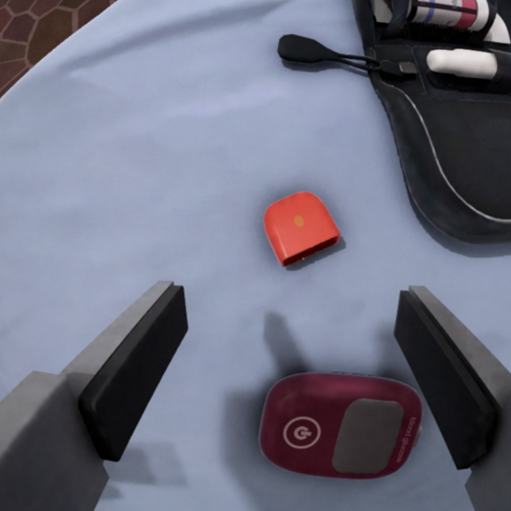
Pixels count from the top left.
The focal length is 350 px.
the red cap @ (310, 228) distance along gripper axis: 6.3 cm
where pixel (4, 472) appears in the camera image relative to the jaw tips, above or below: below
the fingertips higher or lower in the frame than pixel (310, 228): lower
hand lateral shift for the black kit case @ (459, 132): 8.6 cm to the right
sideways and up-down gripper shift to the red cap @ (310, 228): 0.7 cm to the right, 0.7 cm up
